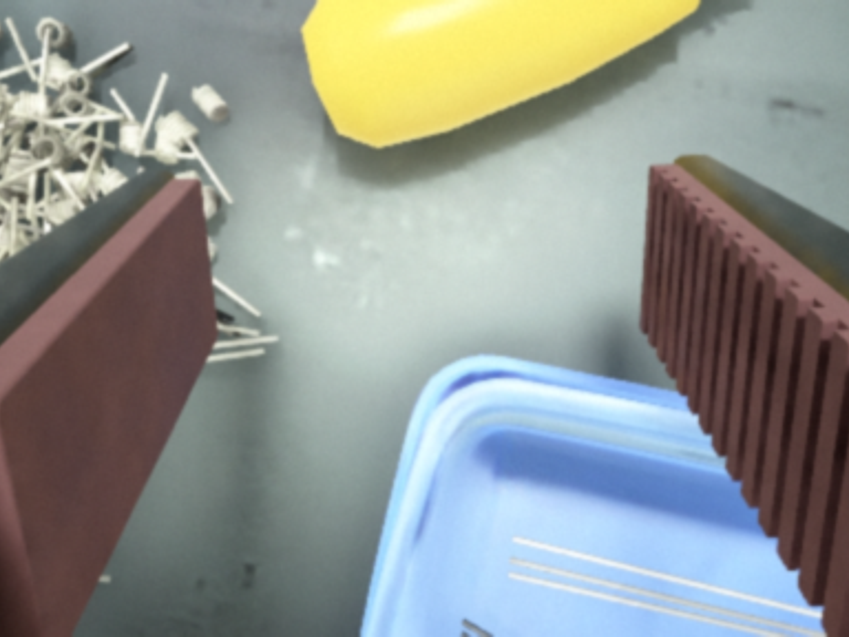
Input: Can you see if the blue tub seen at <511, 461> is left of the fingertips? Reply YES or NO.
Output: NO.
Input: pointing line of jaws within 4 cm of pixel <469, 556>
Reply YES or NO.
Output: NO.
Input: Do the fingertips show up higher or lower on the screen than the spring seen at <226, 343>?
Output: Higher.
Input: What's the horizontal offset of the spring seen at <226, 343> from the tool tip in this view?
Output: Left: 3.1 cm.
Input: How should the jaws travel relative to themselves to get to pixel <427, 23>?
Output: Right: 0.1 cm, then up: 2.3 cm, then forward: 2.9 cm.
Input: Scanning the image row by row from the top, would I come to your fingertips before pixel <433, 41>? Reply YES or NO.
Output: NO.
